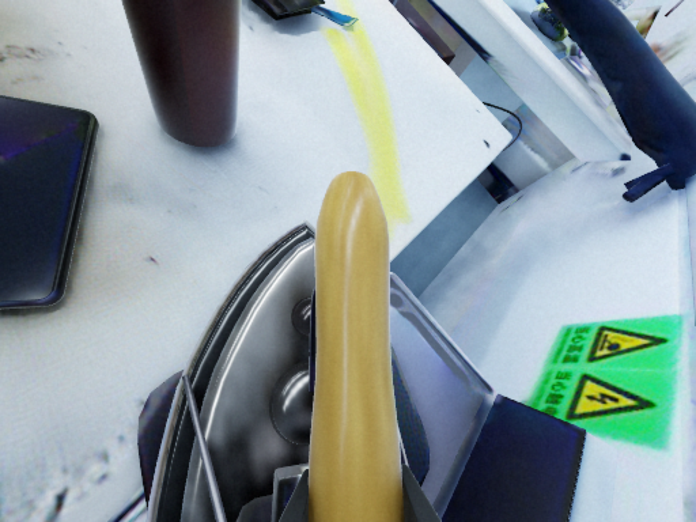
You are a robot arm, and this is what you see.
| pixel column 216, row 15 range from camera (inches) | 6.3 |
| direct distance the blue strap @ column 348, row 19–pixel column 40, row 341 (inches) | 21.7 |
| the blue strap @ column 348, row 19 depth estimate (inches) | 16.7 |
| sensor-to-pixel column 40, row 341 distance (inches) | 6.2 |
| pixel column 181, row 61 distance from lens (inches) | 6.9 |
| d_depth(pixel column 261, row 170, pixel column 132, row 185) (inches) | 2.1 |
